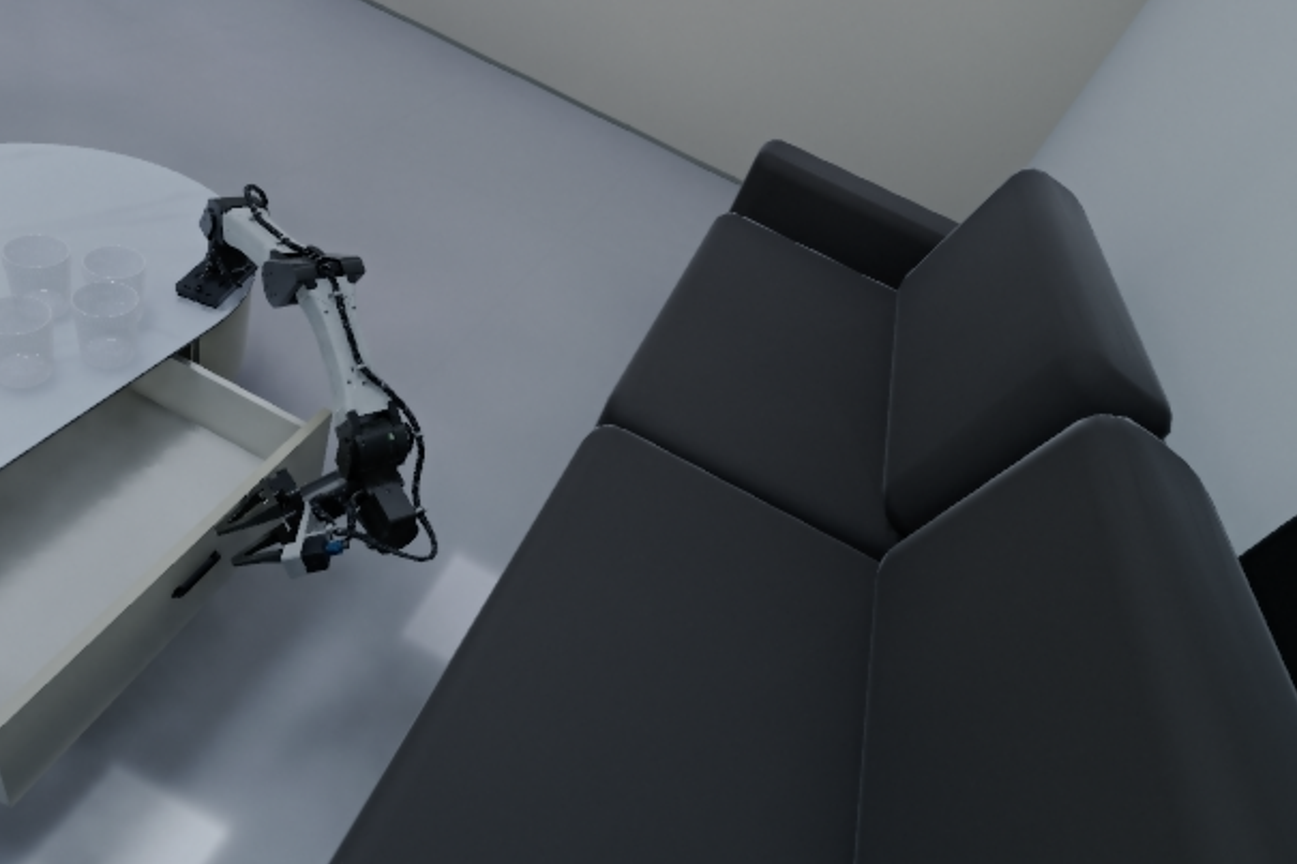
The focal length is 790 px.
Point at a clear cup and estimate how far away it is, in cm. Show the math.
Position in the image: (1, 320)
Edges: (13, 295), (13, 388)
Size in the image = 388 - 295 = 93 px
Actual size ~ 11.8 cm
Distance = focal length * actual size / size in the image = 790 * 11.8 / 93 = 100.2 cm
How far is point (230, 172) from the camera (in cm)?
219.1
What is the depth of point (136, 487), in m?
1.144
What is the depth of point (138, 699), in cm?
113.4
